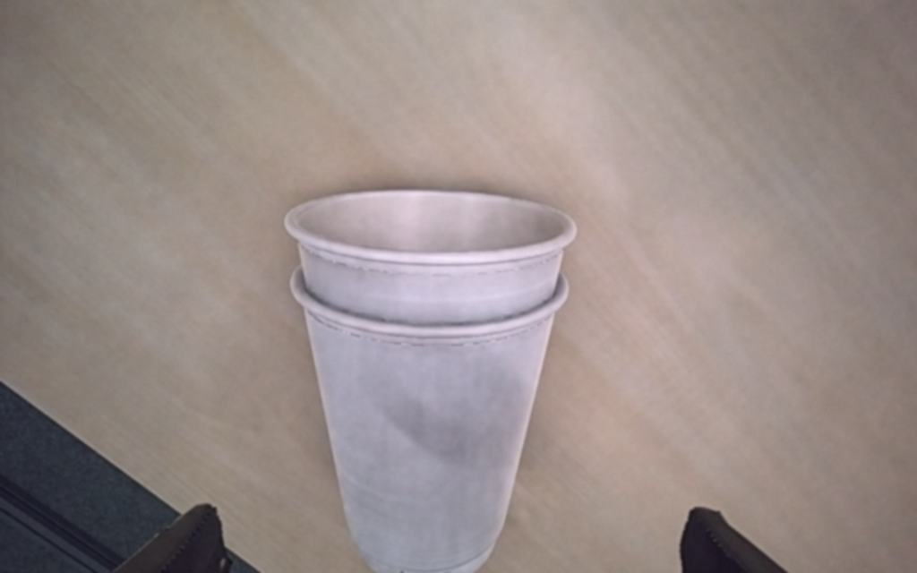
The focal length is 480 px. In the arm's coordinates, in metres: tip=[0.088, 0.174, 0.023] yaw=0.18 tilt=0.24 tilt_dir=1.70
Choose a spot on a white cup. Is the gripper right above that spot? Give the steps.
White cup: pixel (425, 429)
Where the gripper would land: (452, 422)
Offset right in the picture ≈ -0.007 m
Offset up in the picture ≈ -0.002 m
Picture right, in the arm's axes = (cos(yaw), sin(yaw)) = (cos(0.18), sin(0.18)) = (0.984, 0.179)
Picture up, in the arm's axes = (-sin(yaw), cos(yaw)) = (-0.179, 0.984)
Move = offset right × picture right + offset up × picture up = -0.007 × (0.984, 0.179) + (-0.002) × (-0.179, 0.984) = (-0.007, -0.003) m
Target = tip + move = (0.088, 0.174) + (-0.007, -0.003) = (0.081, 0.171) m
Length of the move = √((-0.007)² + (-0.003)²) = 0.008 m
Lined up (within 0.02 m)? 0.008 < 0.02, so yes
